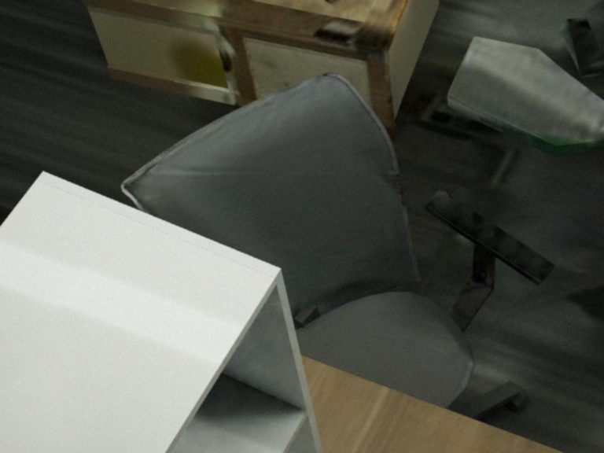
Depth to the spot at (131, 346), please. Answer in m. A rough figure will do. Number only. 1.2
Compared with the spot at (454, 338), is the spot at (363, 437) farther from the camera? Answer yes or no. No.
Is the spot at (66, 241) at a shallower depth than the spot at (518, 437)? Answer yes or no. Yes.
